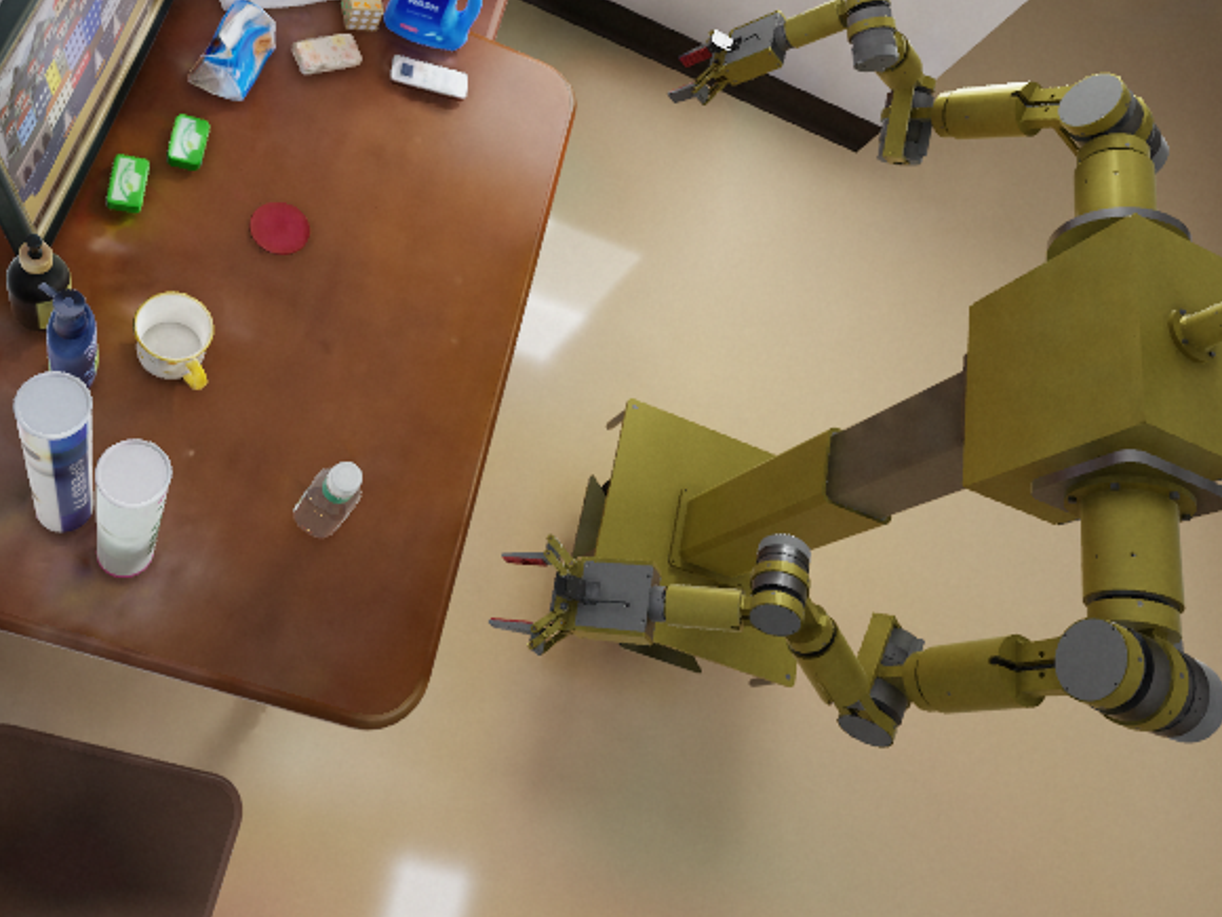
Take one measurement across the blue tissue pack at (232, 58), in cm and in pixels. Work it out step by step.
True span: about 15.3 cm
Endpoints: (212, 92), (263, 10)
Apparent span = sqrt((263 - 212)^2 + (92 - 10)^2) = 97 px
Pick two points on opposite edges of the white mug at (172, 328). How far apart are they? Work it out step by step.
True span: about 12.1 cm
Endpoints: (165, 379), (177, 293)
Apparent span = sqrt((177 - 165)^2 + (379 - 293)^2) = 87 px
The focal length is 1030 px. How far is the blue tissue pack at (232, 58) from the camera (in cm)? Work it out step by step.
Depth = focal length * true span / apparent span = 1030 * 15.3 / 97 = 162.5 cm
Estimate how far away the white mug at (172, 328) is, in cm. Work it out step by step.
Depth = focal length * true span / apparent span = 1030 * 12.1 / 87 = 143.3 cm
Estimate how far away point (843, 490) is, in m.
1.72
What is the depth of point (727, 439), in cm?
235.3
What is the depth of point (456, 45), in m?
1.85
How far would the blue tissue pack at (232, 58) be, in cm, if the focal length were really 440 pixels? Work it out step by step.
Depth = focal length * true span / apparent span = 440 * 15.3 / 97 = 69.4 cm
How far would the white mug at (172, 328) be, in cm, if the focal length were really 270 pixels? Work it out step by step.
Depth = focal length * true span / apparent span = 270 * 12.1 / 87 = 37.6 cm
